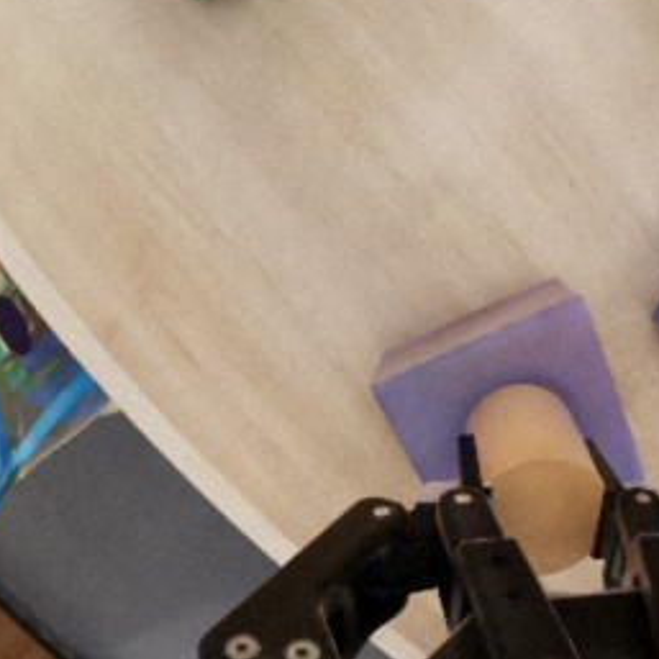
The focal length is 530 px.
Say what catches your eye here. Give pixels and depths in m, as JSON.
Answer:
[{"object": "orange cylindrical block", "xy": [550, 465], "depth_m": 0.117}, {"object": "purple block", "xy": [552, 355], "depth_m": 0.159}]

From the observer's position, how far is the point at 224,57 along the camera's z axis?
0.630 feet

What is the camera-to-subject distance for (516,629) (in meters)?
0.066

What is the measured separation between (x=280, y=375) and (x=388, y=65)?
0.421 ft

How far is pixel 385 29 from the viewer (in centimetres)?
17.9

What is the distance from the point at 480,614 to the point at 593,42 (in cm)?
19.5

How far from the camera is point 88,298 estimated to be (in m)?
0.227

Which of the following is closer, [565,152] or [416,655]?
[565,152]

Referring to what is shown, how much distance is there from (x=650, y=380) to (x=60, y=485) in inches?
68.60

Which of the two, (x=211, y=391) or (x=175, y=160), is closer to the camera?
(x=175, y=160)

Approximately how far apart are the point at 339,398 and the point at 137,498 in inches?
57.68

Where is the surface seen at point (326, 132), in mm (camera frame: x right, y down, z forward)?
(-3, -74, 192)

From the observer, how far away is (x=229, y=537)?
1444 millimetres

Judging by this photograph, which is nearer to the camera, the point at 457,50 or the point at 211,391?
the point at 457,50

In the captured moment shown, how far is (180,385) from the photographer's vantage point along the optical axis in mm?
228

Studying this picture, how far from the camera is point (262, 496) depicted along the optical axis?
23.4 centimetres

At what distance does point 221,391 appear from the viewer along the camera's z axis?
0.225 metres

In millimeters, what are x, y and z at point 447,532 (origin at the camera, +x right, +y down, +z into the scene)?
(24, 42, 102)
